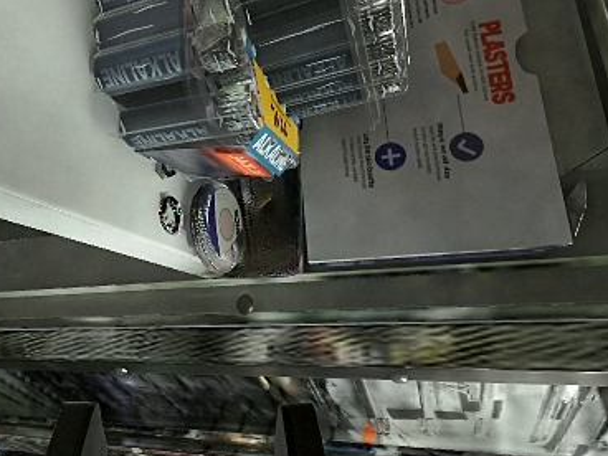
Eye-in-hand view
<question>Would you say the battery packs near x=177, y=109 or pixel x=372, y=250 is farther from the camera? Answer in JSON.</question>
<answer>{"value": "pixel x=372, y=250"}</answer>
<question>what depth is the wick spool near x=218, y=207 at
Report lengths in meters. Answer in JSON.</question>
<answer>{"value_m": 0.201}</answer>
<question>Work out how far pixel x=19, y=432 is from the camera's viewpoint. Report lengths in meters. Answer in JSON.</question>
<answer>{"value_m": 0.415}</answer>
<question>What's the camera's distance to pixel x=81, y=352 (meters)? Answer in JSON.</question>
<answer>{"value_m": 0.226}</answer>
